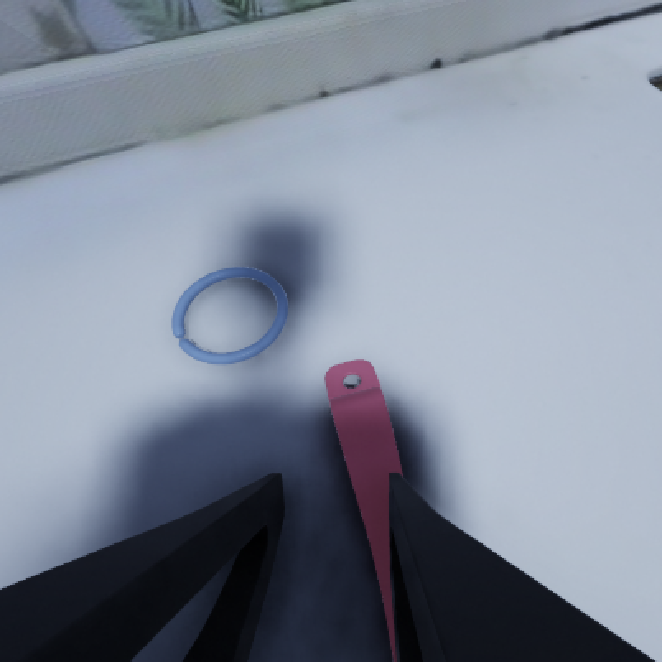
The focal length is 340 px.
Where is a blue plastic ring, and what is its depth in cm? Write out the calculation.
Pixel: (257, 349)
Opposite edges: (173, 315), (288, 315)
Apparent span = 288 - 173 = 115 px
True span ≈ 4.4 cm
Distance = focal length × true span / apparent span = 340 × 4.4 / 115 = 13.0 cm
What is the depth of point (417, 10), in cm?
19.0
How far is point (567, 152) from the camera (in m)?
0.184
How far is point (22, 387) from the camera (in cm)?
12.5
